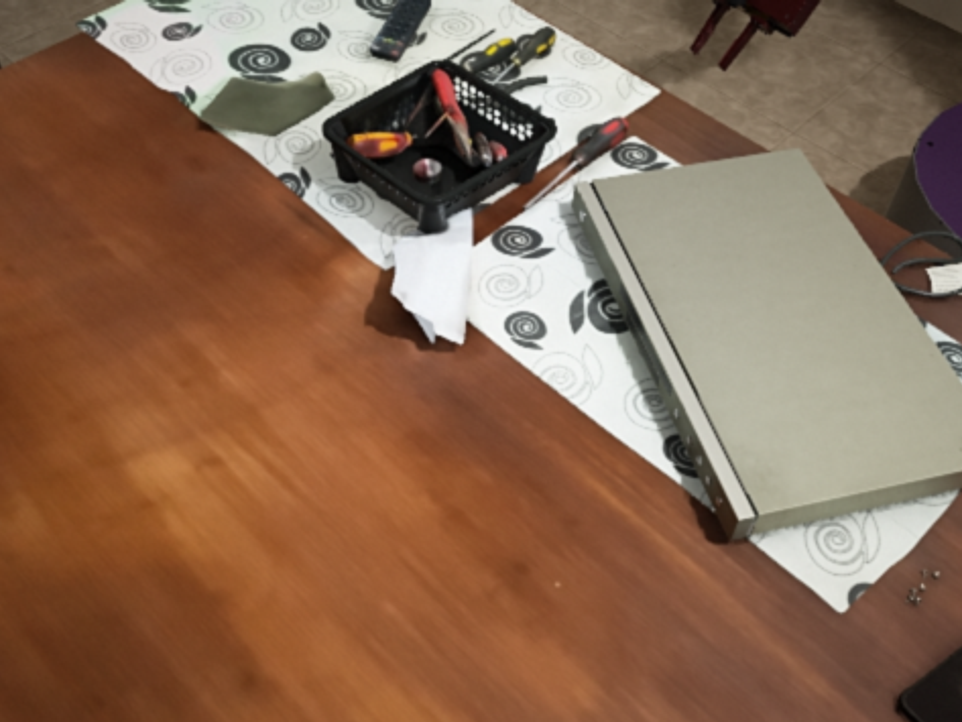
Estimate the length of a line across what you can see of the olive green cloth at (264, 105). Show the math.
Physical size: about 15.5 cm
Endpoints: (201, 110), (333, 101)
Apparent size = sqrt((333 - 201)^2 + (110 - 101)^2) = 132 px
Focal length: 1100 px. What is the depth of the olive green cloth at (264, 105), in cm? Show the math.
Distance = focal length * physical size / apparent size = 1100 * 15.5 / 132 = 129.2 cm
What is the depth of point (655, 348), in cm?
102.9
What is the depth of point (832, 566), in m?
0.935
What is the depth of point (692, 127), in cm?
130.7
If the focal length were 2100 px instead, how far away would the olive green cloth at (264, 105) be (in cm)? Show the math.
Distance = focal length * physical size / apparent size = 2100 * 15.5 / 132 = 246.6 cm
